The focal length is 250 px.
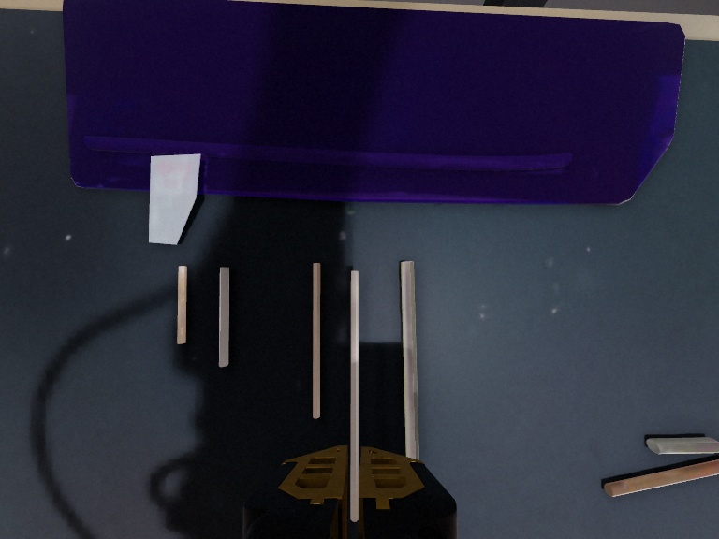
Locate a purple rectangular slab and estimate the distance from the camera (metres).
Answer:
(596, 100), 0.142 metres

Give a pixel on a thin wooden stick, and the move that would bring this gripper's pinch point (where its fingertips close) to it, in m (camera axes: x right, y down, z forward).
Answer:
[354,454], offset (0.000, -0.007, -0.004)

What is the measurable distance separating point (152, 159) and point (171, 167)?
1.2 centimetres

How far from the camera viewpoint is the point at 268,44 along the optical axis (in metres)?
0.146

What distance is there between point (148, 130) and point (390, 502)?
21.4 cm

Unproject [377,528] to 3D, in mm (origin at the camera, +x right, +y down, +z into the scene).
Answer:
(4, 63, 60)

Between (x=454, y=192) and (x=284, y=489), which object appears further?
(x=454, y=192)

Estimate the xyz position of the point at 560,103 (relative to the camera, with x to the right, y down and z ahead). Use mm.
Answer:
(116, -96, 142)

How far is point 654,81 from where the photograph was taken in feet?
0.464

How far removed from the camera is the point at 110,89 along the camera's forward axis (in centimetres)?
14.8

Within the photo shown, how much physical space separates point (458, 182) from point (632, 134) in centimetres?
10.2

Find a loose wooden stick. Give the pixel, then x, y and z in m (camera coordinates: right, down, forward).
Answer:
(412,430), at (0.029, 0.090, 0.137)

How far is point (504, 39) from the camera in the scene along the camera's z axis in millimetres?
143

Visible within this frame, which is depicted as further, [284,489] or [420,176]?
[420,176]

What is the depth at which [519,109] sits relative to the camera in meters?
0.143

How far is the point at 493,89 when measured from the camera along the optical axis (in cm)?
14.3

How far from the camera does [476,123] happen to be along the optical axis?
143mm

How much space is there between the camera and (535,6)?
0.244m

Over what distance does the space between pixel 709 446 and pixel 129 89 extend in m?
0.386
